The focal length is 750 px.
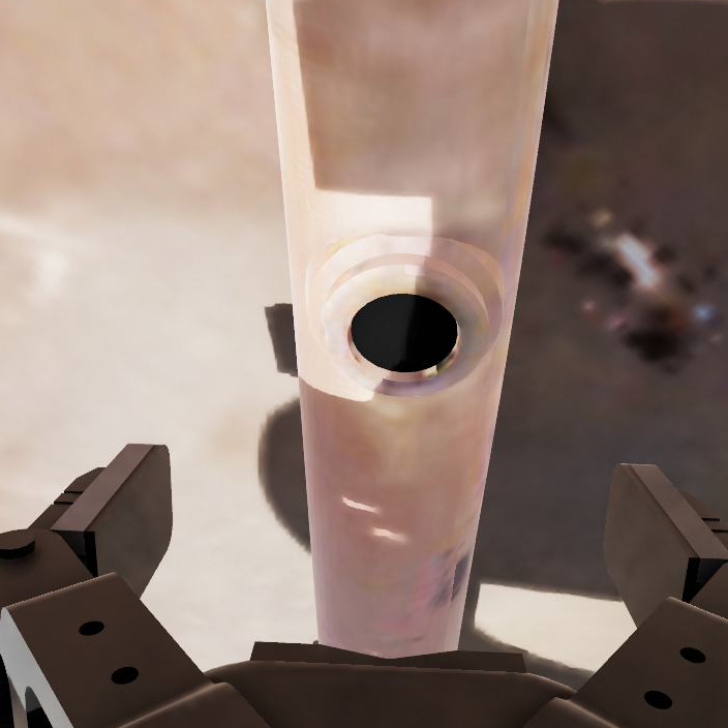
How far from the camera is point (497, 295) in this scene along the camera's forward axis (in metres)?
0.12

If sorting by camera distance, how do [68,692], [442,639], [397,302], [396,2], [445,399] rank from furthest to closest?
[442,639] → [445,399] → [397,302] → [396,2] → [68,692]

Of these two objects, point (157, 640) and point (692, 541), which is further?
point (692, 541)

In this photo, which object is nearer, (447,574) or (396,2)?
(396,2)

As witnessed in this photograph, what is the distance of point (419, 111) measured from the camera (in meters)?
0.10

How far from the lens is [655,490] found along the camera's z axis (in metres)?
0.13

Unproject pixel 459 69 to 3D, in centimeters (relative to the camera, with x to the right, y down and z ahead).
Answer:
(1.2, -3.8, 9.7)

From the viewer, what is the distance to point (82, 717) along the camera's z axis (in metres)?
0.07

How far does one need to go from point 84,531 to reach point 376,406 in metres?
0.05

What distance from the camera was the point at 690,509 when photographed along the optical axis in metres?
0.12

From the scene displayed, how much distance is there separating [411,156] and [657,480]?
0.07m

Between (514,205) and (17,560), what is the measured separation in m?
0.09

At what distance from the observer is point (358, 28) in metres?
0.09

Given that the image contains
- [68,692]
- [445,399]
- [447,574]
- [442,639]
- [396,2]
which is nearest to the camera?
[68,692]

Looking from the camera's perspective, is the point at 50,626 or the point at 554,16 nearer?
the point at 50,626

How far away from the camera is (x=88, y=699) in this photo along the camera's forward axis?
67 millimetres

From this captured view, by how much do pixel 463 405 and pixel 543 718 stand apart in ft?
0.26

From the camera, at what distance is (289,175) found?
0.12m

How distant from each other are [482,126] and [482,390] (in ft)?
0.17

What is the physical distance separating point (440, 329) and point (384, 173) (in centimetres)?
2.6

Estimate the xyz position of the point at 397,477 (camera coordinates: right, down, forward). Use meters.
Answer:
(0.007, 0.022, 0.148)

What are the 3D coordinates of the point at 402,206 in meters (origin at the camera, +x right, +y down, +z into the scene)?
(0.006, -0.023, 0.109)

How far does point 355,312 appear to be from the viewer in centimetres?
11.5
